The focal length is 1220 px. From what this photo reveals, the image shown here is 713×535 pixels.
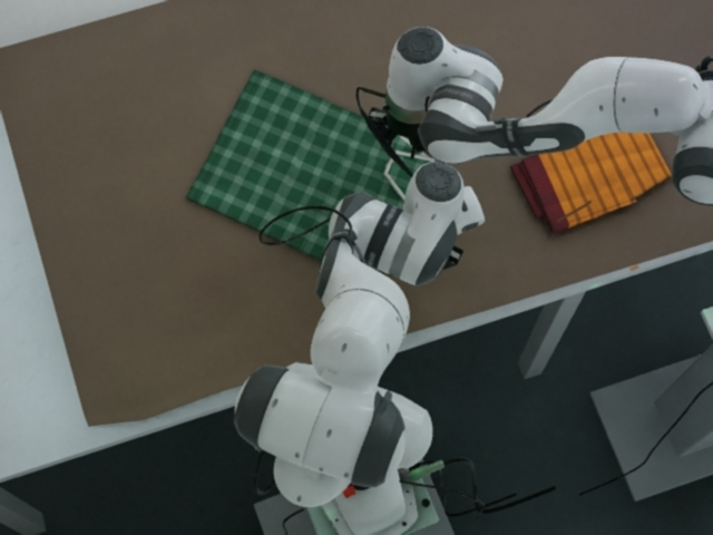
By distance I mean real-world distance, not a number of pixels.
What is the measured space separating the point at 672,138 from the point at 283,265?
76.1cm

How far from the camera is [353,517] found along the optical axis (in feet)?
6.776

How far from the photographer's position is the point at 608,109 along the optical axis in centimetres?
175.6

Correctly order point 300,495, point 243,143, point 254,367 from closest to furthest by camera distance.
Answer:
1. point 300,495
2. point 254,367
3. point 243,143

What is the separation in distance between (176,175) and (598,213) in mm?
773

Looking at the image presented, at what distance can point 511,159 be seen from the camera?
2246mm

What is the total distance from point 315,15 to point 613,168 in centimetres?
64.2

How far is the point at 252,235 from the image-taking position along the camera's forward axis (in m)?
2.196

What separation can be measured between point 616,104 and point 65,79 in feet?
3.571

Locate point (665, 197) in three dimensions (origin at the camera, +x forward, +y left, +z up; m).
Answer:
(2.220, -0.565, 0.127)

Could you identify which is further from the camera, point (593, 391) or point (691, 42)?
point (593, 391)

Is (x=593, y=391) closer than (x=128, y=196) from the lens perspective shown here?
No

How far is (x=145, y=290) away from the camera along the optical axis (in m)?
2.160

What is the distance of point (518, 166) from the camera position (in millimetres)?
2232

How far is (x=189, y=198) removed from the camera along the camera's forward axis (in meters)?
2.215

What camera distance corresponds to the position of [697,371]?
8.193ft

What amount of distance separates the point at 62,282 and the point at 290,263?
0.406m

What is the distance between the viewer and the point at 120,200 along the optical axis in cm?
222.0

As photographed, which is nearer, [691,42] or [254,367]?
[254,367]

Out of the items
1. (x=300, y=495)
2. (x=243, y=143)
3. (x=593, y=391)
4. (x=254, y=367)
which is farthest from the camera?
(x=593, y=391)

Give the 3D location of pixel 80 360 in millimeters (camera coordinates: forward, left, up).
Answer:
(2116, 480, -162)

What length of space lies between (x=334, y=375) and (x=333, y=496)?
0.182 meters

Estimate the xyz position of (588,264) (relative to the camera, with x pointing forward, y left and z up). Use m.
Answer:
(2.176, -0.416, 0.005)
